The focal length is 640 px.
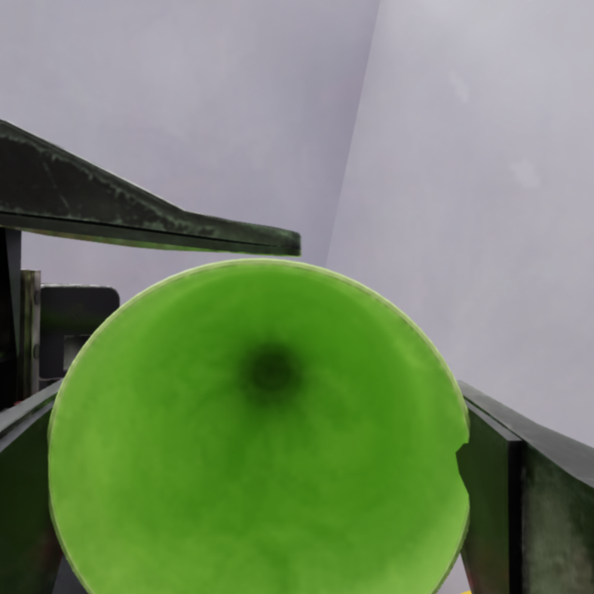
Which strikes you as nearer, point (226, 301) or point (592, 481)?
point (592, 481)

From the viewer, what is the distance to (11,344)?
0.192 m

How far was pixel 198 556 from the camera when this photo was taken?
15.9 cm

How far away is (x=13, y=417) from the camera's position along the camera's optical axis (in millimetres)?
112

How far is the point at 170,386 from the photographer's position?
0.195 meters

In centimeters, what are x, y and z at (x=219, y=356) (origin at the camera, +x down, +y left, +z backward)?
(2.0, 2.6, -21.3)

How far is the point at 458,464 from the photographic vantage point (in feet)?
0.420

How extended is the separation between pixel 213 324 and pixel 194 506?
0.182ft

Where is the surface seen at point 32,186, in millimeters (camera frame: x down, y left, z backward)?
(-25, 60, -143)

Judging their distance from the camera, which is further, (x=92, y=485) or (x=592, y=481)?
(x=92, y=485)

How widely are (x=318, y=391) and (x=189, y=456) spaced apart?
5.0 cm

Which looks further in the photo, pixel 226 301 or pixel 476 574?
pixel 226 301

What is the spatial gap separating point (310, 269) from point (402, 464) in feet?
0.241

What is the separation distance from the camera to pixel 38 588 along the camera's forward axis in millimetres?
116

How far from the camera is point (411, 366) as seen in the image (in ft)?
0.501

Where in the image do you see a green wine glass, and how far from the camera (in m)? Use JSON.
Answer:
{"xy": [279, 406], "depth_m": 0.223}

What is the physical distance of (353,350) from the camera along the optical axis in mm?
198

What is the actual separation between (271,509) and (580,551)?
0.117 metres
